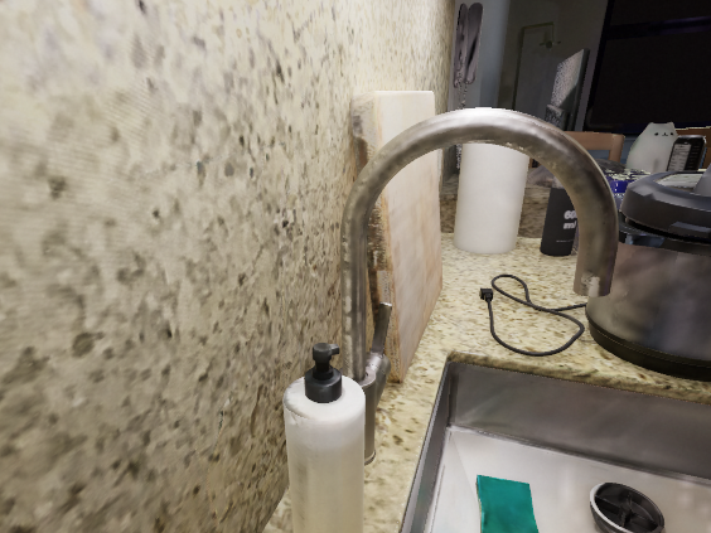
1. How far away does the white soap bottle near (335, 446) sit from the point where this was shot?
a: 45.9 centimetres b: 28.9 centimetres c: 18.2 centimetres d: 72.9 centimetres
b
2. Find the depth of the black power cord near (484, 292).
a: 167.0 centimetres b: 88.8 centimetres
b
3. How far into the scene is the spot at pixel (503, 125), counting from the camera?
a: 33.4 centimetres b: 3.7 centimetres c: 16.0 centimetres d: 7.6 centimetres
a
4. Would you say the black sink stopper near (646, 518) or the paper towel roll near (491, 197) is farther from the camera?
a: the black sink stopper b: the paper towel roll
b
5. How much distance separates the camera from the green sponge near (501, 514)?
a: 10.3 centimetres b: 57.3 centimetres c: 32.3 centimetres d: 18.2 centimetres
b
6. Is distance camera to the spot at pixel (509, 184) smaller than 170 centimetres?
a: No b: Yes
b
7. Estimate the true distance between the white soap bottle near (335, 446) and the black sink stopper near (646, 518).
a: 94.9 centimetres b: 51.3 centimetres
b
